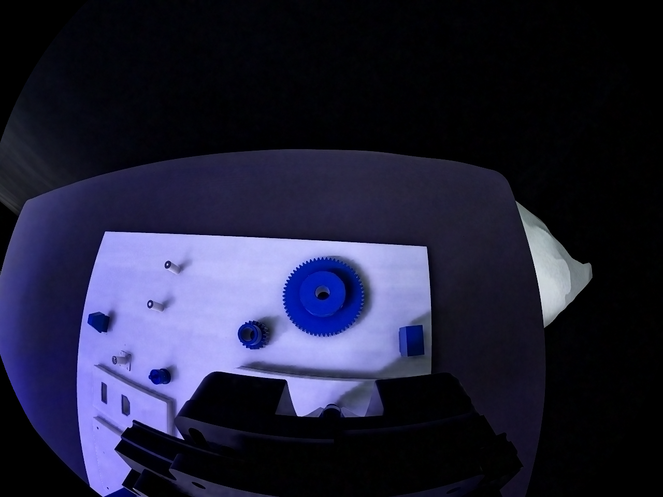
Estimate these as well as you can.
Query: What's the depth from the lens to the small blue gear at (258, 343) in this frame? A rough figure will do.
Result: around 16 cm
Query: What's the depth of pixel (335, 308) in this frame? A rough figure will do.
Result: around 16 cm
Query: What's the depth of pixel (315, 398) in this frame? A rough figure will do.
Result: around 14 cm
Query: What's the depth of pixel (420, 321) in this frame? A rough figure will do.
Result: around 18 cm
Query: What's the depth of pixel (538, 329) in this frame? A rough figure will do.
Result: around 17 cm
